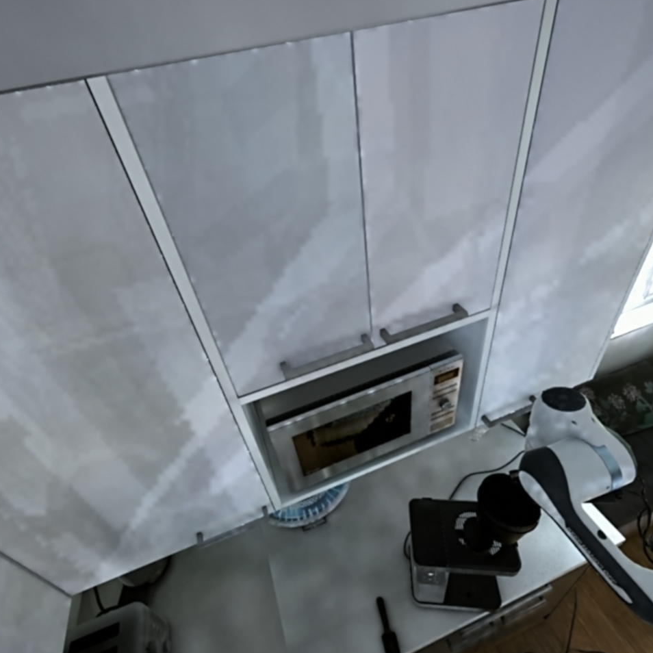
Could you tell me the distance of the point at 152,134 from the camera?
412 millimetres

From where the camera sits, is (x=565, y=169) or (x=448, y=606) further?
(x=448, y=606)

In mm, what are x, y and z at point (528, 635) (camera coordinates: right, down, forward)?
(952, 1455, 1769)

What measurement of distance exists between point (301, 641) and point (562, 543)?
35.14 inches

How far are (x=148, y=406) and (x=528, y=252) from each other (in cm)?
75.7

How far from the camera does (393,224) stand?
588mm

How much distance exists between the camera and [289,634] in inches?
44.78

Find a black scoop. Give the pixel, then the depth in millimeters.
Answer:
(387,638), 1100 millimeters

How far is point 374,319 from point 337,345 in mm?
83

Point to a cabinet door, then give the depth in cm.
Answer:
[560, 338], 94.3 cm

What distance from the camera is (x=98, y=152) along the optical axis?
40.4 centimetres

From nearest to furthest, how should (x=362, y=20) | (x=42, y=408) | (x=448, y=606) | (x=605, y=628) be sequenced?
(x=362, y=20)
(x=42, y=408)
(x=448, y=606)
(x=605, y=628)

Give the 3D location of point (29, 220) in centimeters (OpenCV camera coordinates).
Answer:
(-34.1, -12.2, 41.6)

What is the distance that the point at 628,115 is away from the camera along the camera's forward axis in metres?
0.628

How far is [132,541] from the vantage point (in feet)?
2.645

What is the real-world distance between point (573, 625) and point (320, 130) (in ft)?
7.694

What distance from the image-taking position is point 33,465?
1.987 feet

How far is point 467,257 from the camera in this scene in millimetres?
681

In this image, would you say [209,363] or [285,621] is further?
[285,621]
